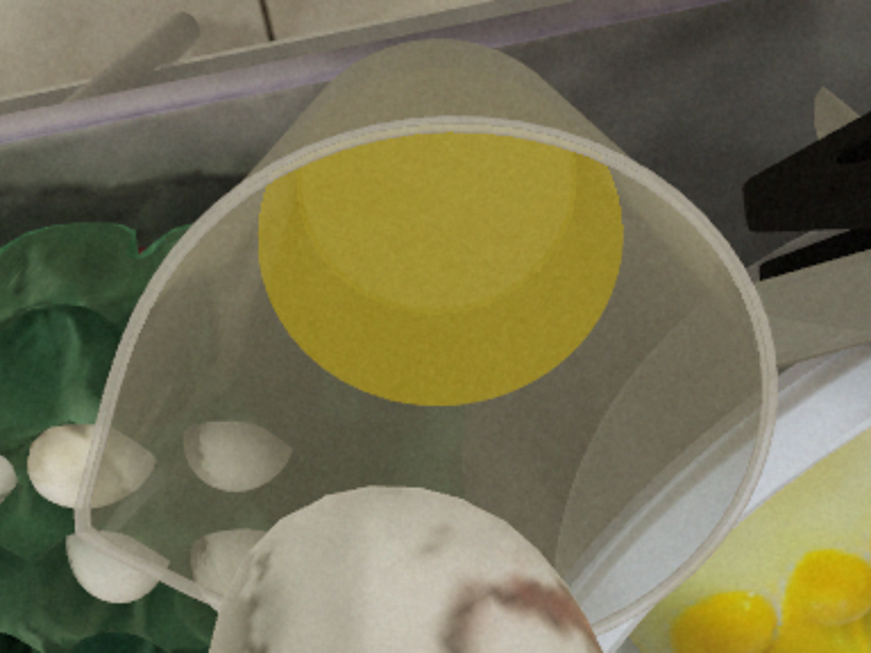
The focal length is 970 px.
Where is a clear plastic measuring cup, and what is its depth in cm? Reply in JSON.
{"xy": [633, 363], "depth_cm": 19.3}
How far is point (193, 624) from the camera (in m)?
0.377
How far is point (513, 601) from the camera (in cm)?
9.6
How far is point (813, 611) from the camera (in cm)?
43.1
